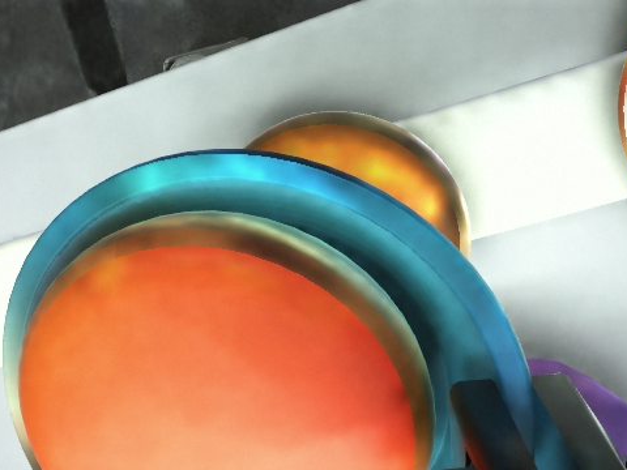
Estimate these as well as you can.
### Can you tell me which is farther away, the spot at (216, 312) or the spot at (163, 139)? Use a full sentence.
In terms of distance to the camera, between the spot at (216, 312) and the spot at (163, 139) the larger belongs to the spot at (163, 139).

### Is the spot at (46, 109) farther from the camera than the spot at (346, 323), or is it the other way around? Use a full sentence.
Between the spot at (46, 109) and the spot at (346, 323), the object deeper in the scene is the spot at (46, 109).

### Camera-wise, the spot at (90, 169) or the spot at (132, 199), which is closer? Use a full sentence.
When the spot at (90, 169) and the spot at (132, 199) are compared by distance to the camera, the closer is the spot at (132, 199).

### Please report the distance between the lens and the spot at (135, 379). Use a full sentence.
The z-distance from the camera to the spot at (135, 379) is 16.2cm.

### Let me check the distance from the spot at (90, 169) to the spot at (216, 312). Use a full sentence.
The distance from the spot at (90, 169) to the spot at (216, 312) is 13.2cm.

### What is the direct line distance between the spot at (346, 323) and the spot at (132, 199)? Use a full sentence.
In the real scene, the spot at (346, 323) and the spot at (132, 199) are separated by 4.2cm, point to point.

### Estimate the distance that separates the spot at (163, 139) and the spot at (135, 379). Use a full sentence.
The straight-line distance between the spot at (163, 139) and the spot at (135, 379) is 11.7cm.

